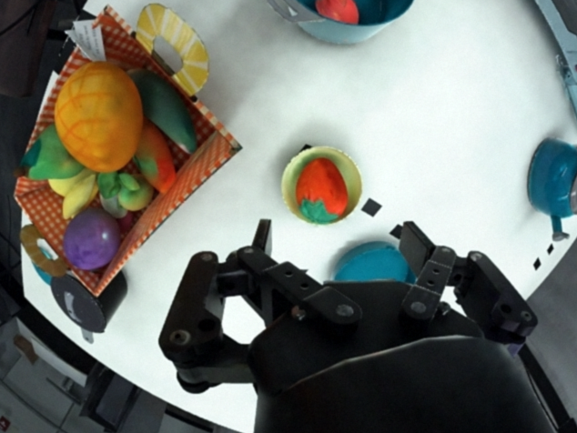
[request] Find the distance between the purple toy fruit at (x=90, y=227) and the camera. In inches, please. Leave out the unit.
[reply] 9
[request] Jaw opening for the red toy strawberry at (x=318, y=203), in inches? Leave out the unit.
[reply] 2
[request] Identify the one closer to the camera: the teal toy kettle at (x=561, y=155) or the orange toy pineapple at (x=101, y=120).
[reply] orange toy pineapple
